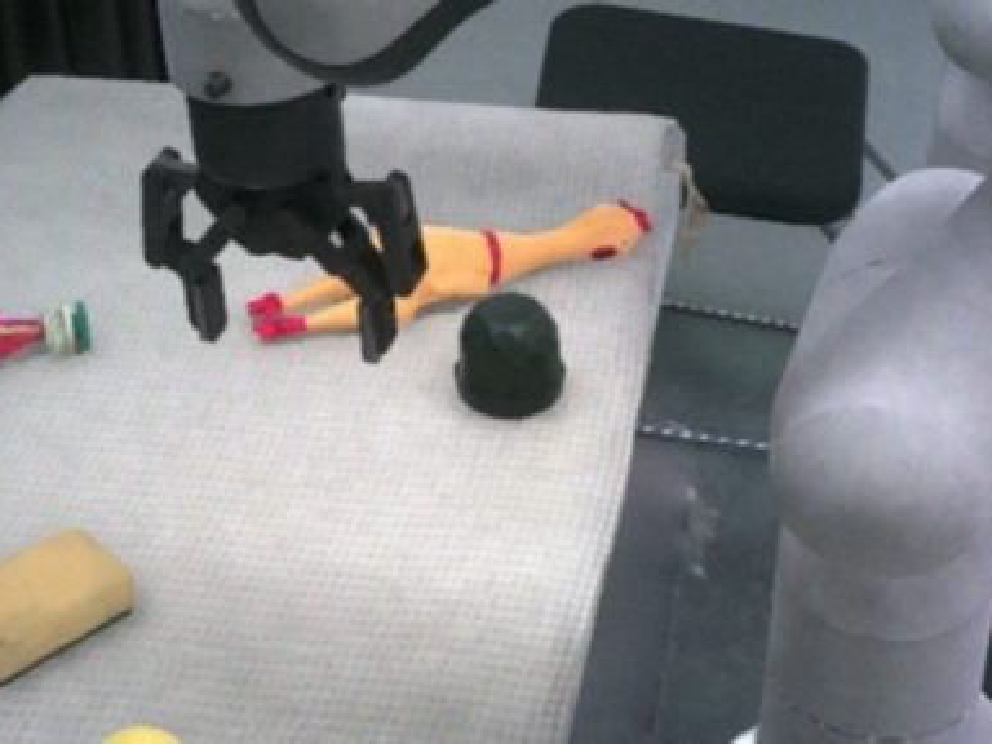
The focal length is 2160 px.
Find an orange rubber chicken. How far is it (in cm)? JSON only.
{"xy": [458, 259], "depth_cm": 168.3}
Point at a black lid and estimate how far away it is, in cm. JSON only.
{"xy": [476, 406], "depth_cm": 156.9}
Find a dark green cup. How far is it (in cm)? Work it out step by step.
Position in the image: (507, 360)
Edges: (508, 292), (508, 400)
Size in the image = 400 - 292 = 108 px
Physical size ≈ 8.0 cm
Depth = focal length × physical size / size in the image = 2160 × 8.0 / 108 = 160.0 cm
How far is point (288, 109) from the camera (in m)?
1.02
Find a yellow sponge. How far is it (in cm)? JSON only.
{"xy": [73, 595], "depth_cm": 137.0}
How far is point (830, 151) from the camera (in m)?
2.41
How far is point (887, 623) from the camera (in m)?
1.04
